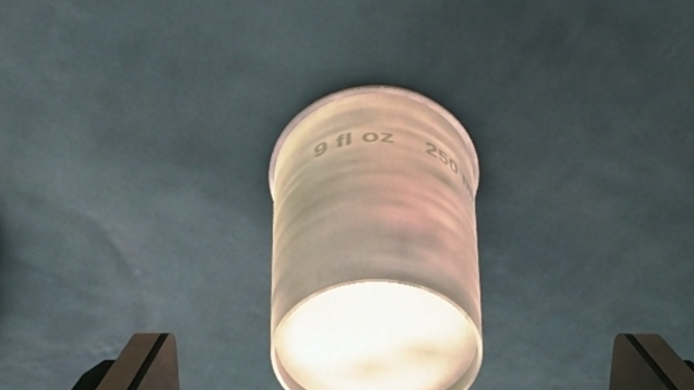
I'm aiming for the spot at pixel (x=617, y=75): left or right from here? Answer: right
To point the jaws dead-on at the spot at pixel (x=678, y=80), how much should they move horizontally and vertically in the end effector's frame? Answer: 97 mm to the right, then 47 mm up
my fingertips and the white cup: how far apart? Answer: 47 mm
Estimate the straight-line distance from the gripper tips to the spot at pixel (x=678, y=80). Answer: 141 mm
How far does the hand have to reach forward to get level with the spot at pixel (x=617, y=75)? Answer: 91 mm
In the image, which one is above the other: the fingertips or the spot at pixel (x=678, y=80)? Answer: the spot at pixel (x=678, y=80)
